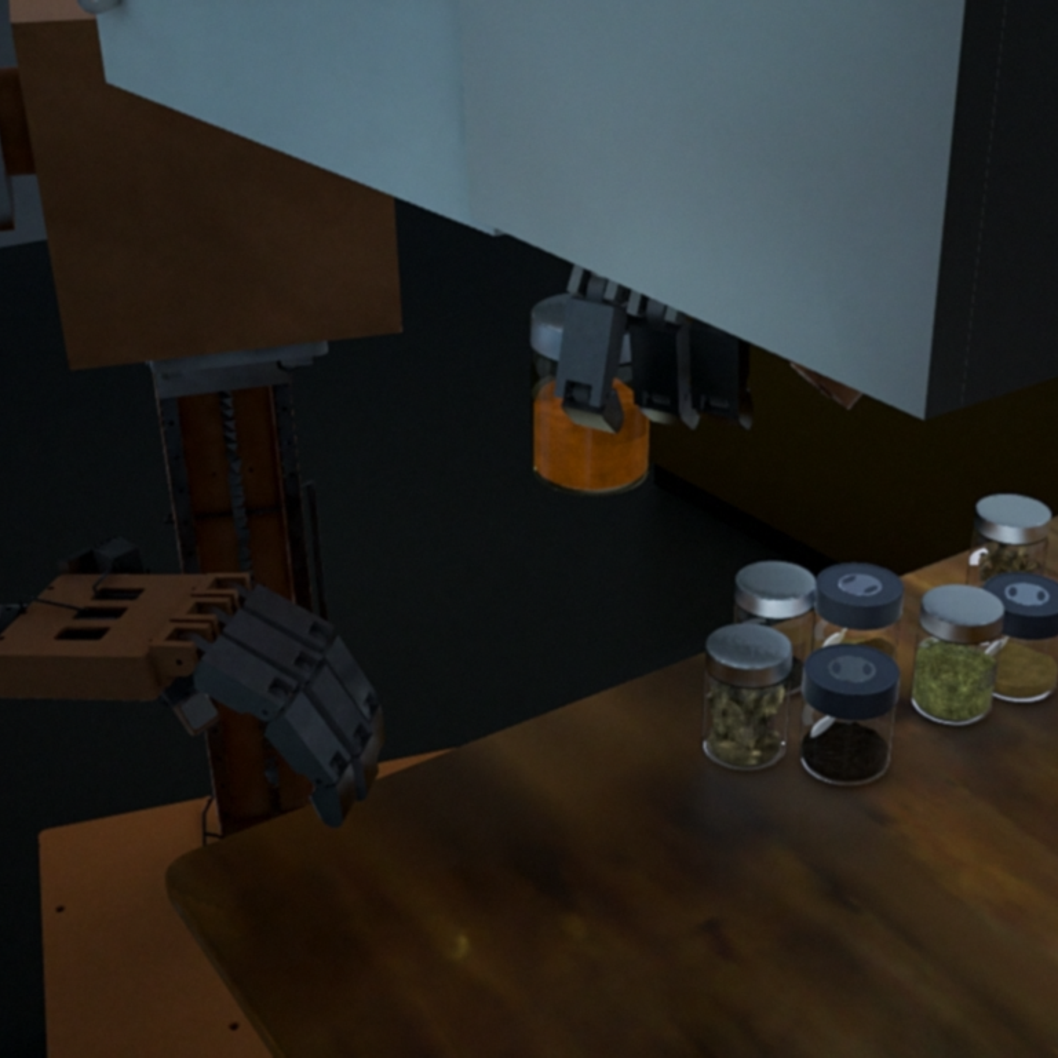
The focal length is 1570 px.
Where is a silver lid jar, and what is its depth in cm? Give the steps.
Location: (958, 700)
Edge pixels: (913, 670), (995, 681)
Span in pixels = √((995 - 913)² + (681 - 670)²) = 83 px
Physical span ≈ 8.0 cm
Distance from the camera = focal length · physical span / span in pixels = 1570 · 8.0 / 83 = 151.3 cm
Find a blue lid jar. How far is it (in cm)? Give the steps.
Location: (832, 754)
Edge pixels: (799, 739), (891, 748)
Span in pixels = √((891 - 799)² + (748 - 739)²) = 92 px
Physical span ≈ 8.6 cm
Distance from the camera = focal length · physical span / span in pixels = 1570 · 8.6 / 92 = 146.8 cm
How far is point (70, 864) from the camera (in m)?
1.980
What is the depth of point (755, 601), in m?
1.546
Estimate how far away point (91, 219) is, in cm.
132.1
